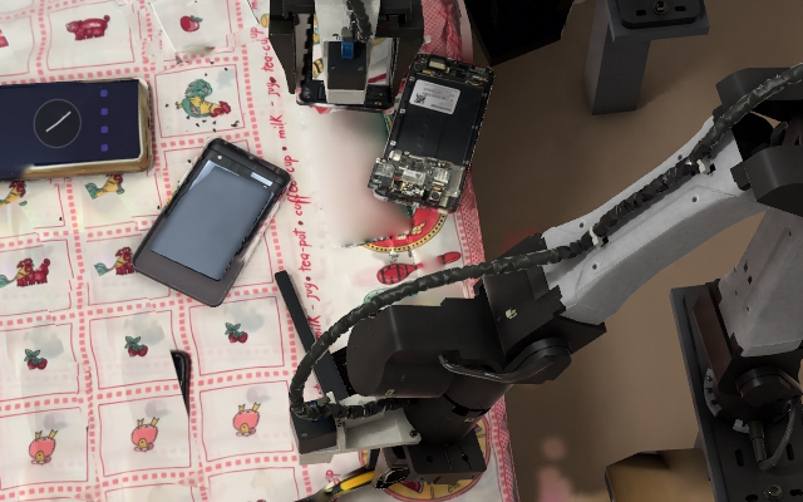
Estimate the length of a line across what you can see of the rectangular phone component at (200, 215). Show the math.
Real size ≈ 8.3 cm
Edges: (169, 197), (254, 246)
Size in pixels = √((254 - 169)² + (246 - 197)²) = 98 px
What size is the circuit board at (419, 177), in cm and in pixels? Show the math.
Real size ≈ 6.4 cm
Edges: (374, 166), (447, 184)
Size in pixels = √((447 - 374)² + (184 - 166)²) = 75 px
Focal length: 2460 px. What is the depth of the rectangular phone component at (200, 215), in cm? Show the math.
Distance = focal length · real size / size in pixels = 2460 · 8.3 / 98 = 208.3 cm
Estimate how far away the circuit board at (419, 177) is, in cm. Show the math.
Distance = focal length · real size / size in pixels = 2460 · 6.4 / 75 = 209.9 cm
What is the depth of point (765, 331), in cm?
178.7
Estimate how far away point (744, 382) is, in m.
1.83
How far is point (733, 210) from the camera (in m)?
1.61
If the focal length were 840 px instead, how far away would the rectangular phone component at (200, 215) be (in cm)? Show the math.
Distance = focal length · real size / size in pixels = 840 · 8.3 / 98 = 71.1 cm
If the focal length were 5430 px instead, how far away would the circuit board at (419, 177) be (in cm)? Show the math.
Distance = focal length · real size / size in pixels = 5430 · 6.4 / 75 = 463.4 cm
